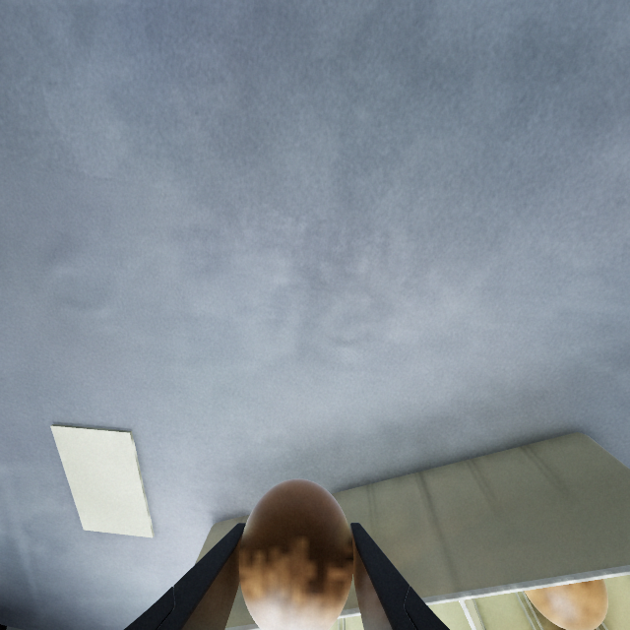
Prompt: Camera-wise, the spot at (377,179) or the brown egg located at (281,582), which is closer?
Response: the brown egg located at (281,582)

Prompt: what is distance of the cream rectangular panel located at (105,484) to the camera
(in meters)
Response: 0.213 metres

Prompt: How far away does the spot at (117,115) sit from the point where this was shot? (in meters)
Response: 0.138 metres

